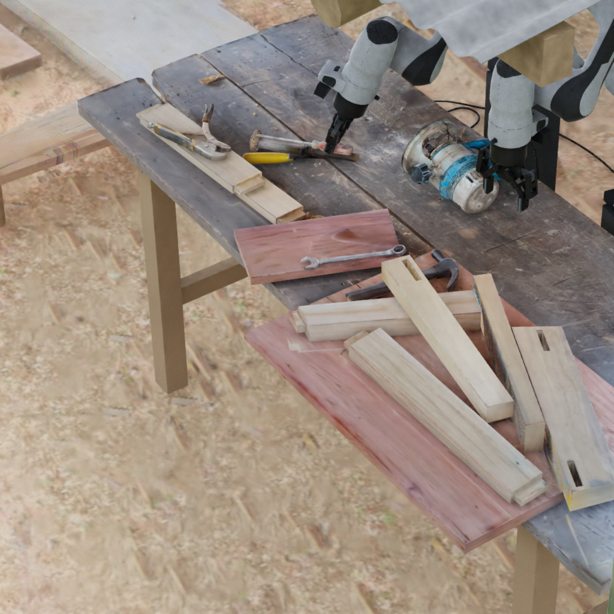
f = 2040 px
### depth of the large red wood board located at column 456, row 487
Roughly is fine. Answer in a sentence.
The distance from the camera to the large red wood board located at column 456, row 487 is 390 cm.

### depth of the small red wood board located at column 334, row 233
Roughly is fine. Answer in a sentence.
The distance from the camera to the small red wood board located at column 334, row 233 is 452 cm.

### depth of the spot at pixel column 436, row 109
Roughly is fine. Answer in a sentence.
The distance from the camera to the spot at pixel column 436, row 109 is 495 cm.

